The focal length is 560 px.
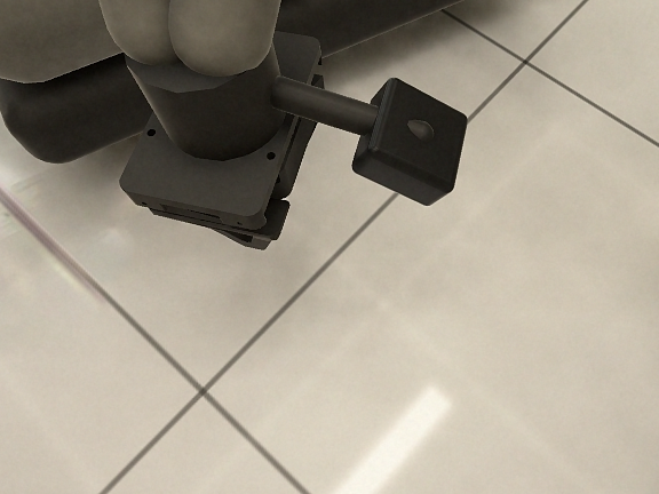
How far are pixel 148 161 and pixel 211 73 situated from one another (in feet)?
0.205

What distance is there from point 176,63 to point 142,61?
12 millimetres

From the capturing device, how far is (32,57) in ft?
1.182

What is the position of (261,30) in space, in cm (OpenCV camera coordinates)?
(-2.4, -7.7, 20.1)

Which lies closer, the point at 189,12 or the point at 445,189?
the point at 189,12

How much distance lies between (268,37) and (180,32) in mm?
31

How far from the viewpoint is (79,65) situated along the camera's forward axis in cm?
38.7

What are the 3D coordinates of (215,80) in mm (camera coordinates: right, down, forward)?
(-42, -62, 210)

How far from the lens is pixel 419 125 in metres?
0.233

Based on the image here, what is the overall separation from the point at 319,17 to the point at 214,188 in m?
0.250

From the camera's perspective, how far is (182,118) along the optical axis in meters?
0.224

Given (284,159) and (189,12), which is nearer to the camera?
(189,12)

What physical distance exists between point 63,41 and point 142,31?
0.196 m

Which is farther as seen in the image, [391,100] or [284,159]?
[284,159]

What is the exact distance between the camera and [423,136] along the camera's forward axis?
9.15 inches

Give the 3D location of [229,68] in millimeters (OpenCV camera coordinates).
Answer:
(-36, -65, 205)

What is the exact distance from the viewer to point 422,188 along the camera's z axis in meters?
0.236

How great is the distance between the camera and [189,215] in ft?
0.884

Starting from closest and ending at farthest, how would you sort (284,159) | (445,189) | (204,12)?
(204,12) → (445,189) → (284,159)

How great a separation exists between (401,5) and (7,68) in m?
0.293

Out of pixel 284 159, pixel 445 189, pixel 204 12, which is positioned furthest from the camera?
pixel 284 159

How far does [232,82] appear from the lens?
211mm

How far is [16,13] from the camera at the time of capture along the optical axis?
33.9 cm
